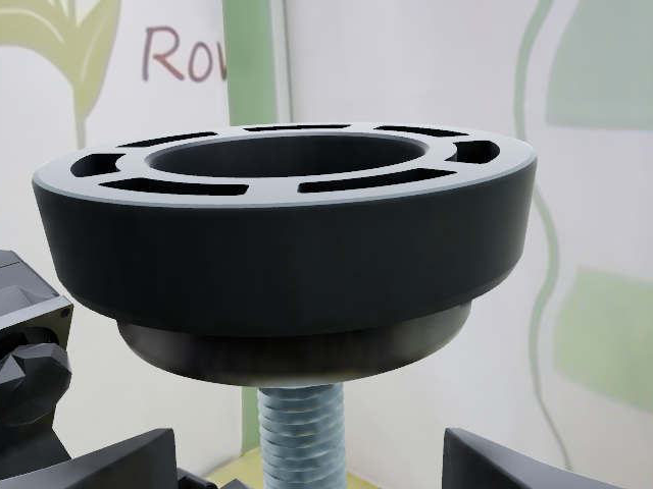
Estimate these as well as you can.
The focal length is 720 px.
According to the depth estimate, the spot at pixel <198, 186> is 7.1 centimetres from the camera.
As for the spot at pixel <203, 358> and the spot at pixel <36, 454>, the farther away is the spot at pixel <36, 454>.
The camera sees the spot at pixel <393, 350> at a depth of 7.5 centimetres.
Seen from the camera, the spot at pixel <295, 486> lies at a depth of 9.6 centimetres.
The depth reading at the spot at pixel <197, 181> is 7.2 centimetres.
